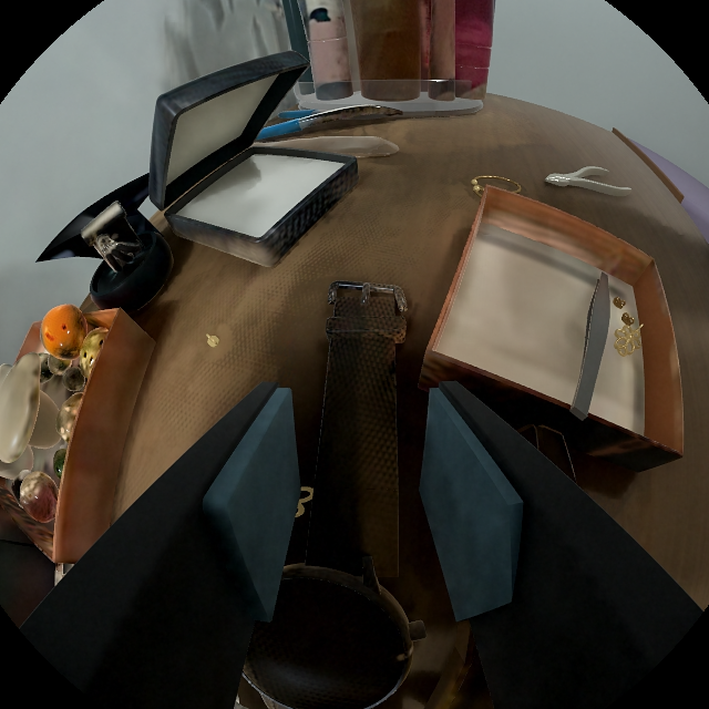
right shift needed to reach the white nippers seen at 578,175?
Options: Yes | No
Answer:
Yes
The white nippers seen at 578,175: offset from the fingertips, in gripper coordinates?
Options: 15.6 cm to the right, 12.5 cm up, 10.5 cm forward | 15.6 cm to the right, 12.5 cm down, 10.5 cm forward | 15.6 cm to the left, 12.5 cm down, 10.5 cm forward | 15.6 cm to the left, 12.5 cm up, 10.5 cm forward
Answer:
15.6 cm to the right, 12.5 cm up, 10.5 cm forward
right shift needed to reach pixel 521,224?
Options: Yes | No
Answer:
Yes
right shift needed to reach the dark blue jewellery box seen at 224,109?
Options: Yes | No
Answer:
No
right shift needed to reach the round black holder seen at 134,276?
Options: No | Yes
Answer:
No
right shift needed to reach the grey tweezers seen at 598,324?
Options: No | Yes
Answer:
Yes
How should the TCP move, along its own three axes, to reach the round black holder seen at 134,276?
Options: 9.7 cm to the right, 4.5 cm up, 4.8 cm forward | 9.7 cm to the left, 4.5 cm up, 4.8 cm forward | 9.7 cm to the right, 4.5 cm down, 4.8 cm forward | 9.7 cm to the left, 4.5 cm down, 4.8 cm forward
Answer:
9.7 cm to the left, 4.5 cm up, 4.8 cm forward
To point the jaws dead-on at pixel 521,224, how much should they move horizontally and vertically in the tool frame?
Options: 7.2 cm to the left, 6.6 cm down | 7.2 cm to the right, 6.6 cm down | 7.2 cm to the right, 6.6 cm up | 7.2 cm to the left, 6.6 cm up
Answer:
7.2 cm to the right, 6.6 cm up
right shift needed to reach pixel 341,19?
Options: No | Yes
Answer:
No
